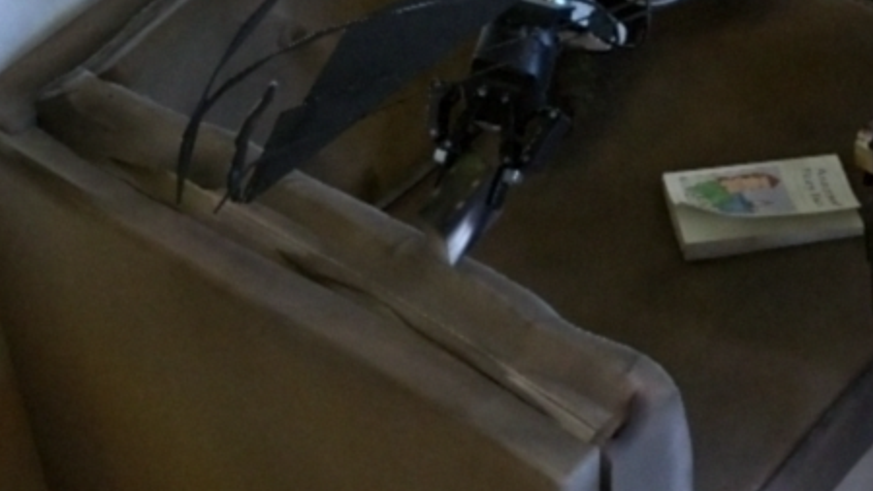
What does the book at (769, 193) measure lengthwise?
a. 11 centimeters
b. 20 centimeters
b
How far is the book at (769, 193) from me, looking through this camera?
a. 311 centimeters
b. 213 centimeters
a
